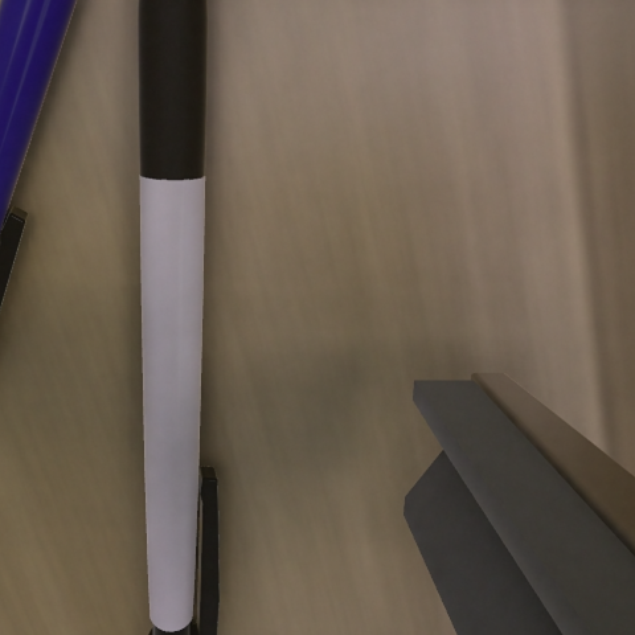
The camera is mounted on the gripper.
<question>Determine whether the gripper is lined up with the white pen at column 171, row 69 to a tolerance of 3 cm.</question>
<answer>No.</answer>
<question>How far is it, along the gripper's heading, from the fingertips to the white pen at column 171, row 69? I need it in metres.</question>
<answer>0.012 m.</answer>
